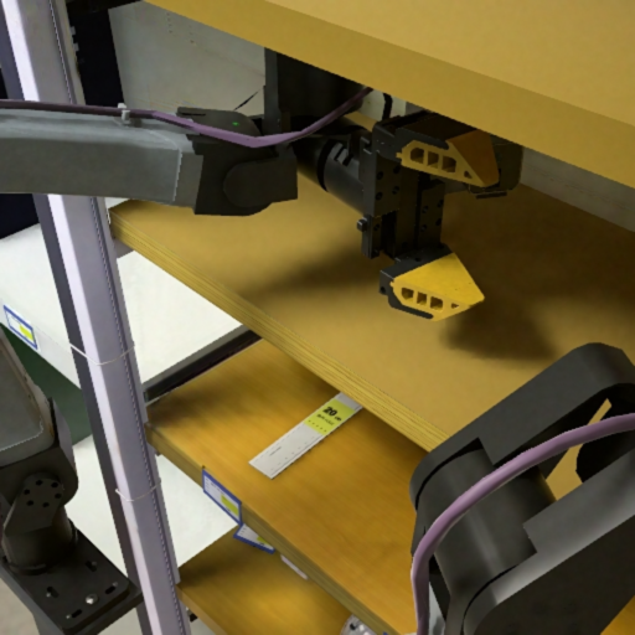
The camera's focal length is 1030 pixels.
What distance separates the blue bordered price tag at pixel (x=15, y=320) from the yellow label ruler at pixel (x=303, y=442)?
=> 0.420 metres.
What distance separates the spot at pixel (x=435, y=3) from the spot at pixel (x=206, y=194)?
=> 0.267 metres.
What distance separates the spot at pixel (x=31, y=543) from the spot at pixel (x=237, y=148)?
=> 0.411 metres.
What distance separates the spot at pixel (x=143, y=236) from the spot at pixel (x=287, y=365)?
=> 0.314 metres.
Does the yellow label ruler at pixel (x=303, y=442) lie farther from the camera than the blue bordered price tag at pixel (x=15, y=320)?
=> No.
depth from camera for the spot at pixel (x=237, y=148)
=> 0.745 metres.
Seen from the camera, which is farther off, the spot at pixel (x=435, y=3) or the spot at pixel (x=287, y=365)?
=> The spot at pixel (x=287, y=365).
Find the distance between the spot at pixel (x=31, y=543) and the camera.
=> 0.909 metres.
